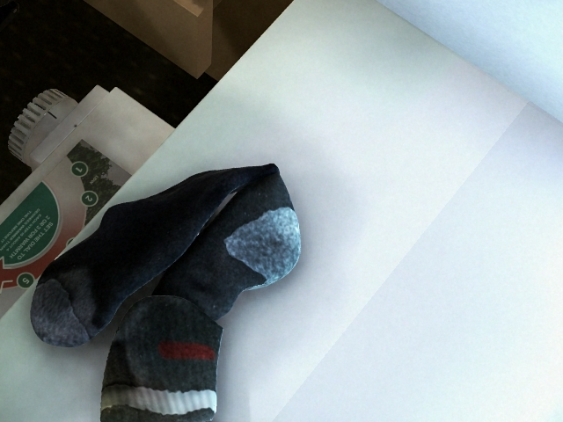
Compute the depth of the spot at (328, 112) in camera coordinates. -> 102.3 cm.
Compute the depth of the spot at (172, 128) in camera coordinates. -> 119.9 cm.
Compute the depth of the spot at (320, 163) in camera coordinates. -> 100.7 cm.
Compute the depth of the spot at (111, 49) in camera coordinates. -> 192.3 cm.
